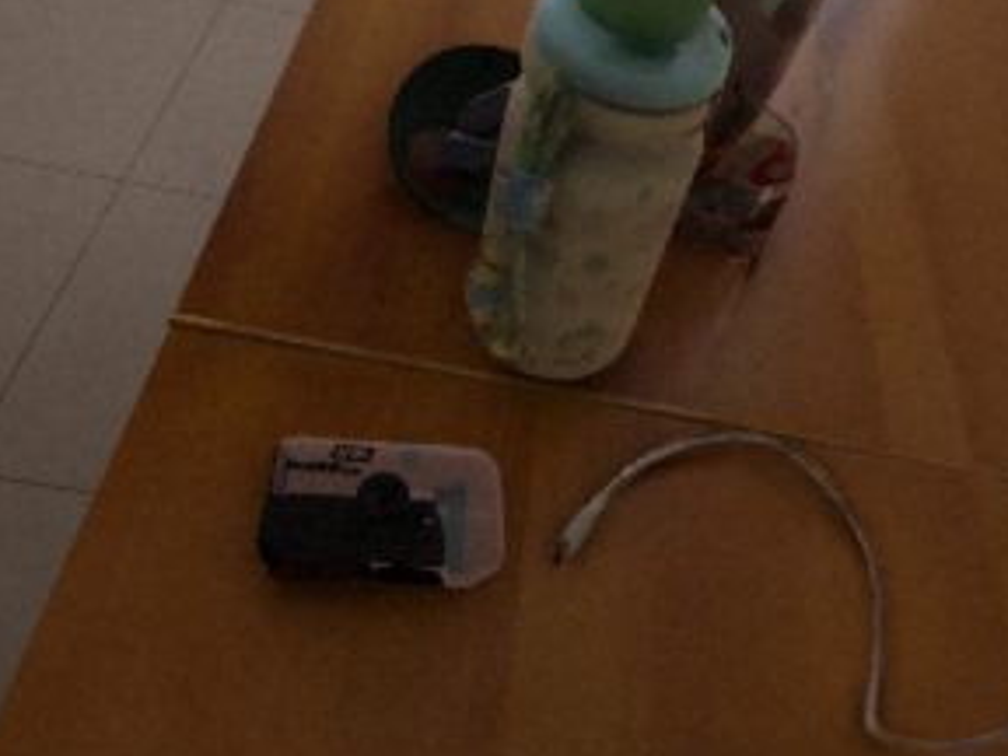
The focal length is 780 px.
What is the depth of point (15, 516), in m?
1.057
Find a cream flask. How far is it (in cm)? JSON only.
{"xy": [533, 292], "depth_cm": 32.9}
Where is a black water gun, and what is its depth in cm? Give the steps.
Pixel: (404, 530)
Opposite edges: (262, 506), (503, 516)
Span in the image = sqrt((503 - 262)^2 + (516 - 506)^2) = 241 px
Actual span: about 9.4 cm
Distance = focal length * actual span / span in the image = 780 * 9.4 / 241 = 30.4 cm
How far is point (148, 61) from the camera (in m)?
1.574
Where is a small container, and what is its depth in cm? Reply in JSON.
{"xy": [768, 176], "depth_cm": 42.1}
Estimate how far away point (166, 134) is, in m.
1.475
